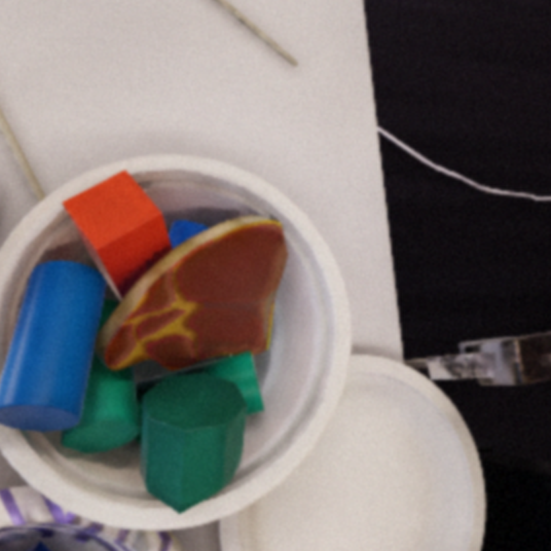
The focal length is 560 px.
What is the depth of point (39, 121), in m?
0.291
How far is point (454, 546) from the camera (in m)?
0.307
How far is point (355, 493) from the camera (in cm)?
30.3
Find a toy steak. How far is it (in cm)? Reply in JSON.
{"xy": [176, 310], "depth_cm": 23.7}
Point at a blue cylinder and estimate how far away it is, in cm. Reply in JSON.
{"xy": [47, 392], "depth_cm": 19.3}
